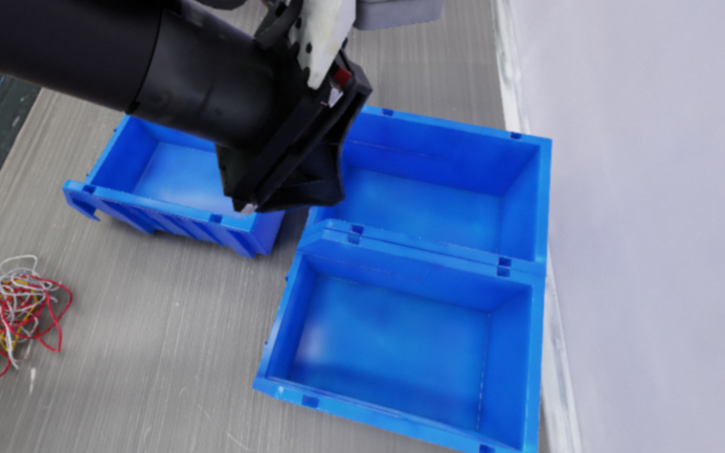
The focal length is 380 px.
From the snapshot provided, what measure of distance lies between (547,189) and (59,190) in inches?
23.56

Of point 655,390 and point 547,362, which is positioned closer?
point 655,390

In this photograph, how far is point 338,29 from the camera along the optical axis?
0.150m

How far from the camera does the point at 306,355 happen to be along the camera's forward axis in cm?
41.7

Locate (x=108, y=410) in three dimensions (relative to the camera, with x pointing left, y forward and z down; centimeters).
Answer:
(26.8, 39.5, 19.3)

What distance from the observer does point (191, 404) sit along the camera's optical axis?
0.399 m

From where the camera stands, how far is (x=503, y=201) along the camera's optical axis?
0.489 meters

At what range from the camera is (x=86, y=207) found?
447 mm

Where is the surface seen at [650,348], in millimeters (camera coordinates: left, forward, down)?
(-237, 324, 101)

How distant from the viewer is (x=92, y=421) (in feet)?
1.282

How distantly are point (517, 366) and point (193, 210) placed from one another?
0.327m

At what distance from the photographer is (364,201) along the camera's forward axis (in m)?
0.494

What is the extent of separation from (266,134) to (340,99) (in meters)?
0.040

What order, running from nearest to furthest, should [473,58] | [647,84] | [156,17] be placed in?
[156,17] → [647,84] → [473,58]

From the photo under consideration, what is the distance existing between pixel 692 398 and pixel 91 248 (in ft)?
2.003

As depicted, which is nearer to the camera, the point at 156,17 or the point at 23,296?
the point at 156,17

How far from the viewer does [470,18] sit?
63.4 centimetres

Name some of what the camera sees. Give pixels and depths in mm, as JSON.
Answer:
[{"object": "blue bin", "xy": [388, 361], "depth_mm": 416}]
